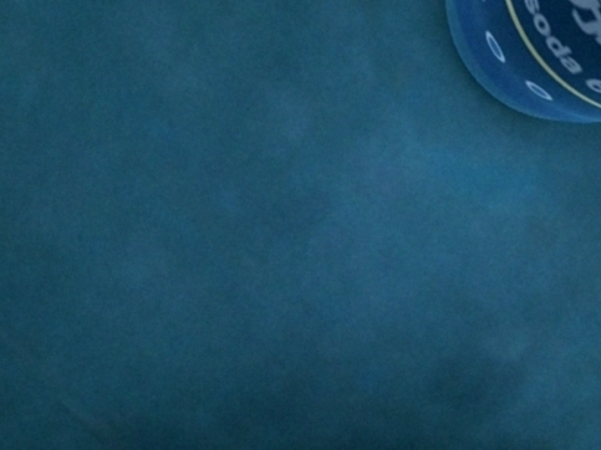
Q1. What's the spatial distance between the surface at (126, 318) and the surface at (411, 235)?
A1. 8.7cm

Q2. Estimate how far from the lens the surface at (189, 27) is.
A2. 17.9cm

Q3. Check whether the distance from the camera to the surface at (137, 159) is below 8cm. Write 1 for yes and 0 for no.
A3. 0

